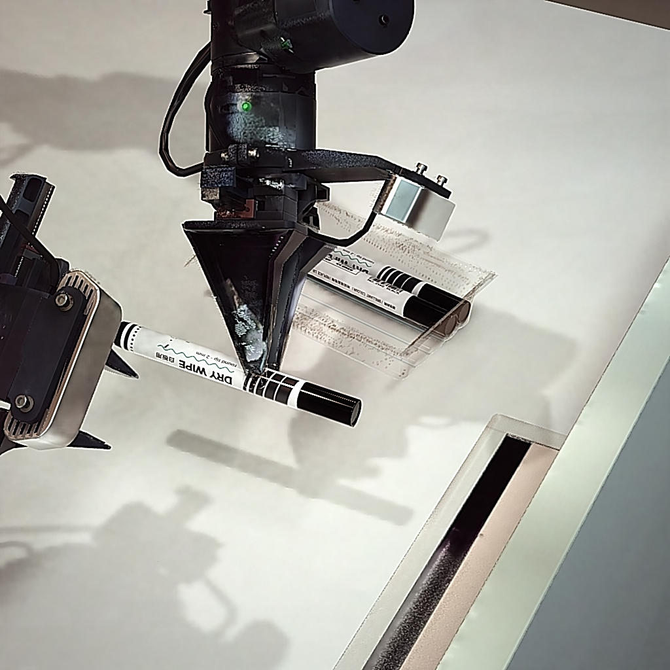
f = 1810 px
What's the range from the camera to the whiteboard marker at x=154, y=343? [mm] 977 mm
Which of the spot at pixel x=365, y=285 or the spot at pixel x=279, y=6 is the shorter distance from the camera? The spot at pixel x=279, y=6
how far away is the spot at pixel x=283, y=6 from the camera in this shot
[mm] 920 mm
